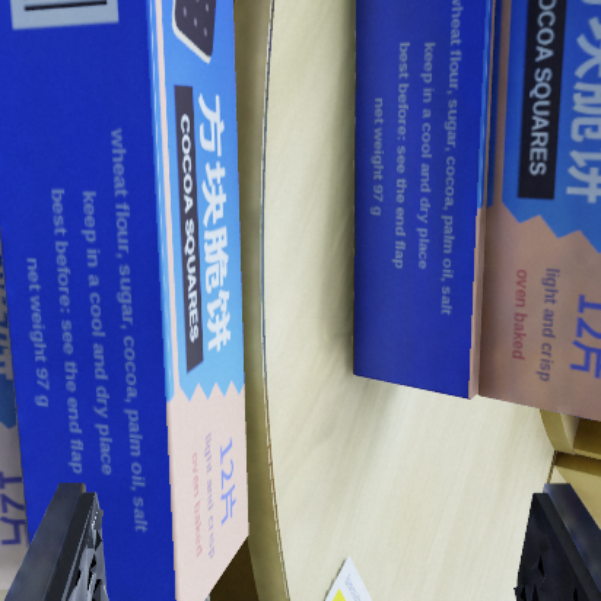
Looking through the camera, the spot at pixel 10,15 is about 18.3 centimeters away.
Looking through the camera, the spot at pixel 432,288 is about 27.0 centimeters away.
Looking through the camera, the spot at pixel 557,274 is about 25.2 centimeters away.
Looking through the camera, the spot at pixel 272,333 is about 24.8 centimeters away.
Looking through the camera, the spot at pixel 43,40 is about 18.3 centimeters away.
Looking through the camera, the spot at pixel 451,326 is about 26.9 centimeters away.
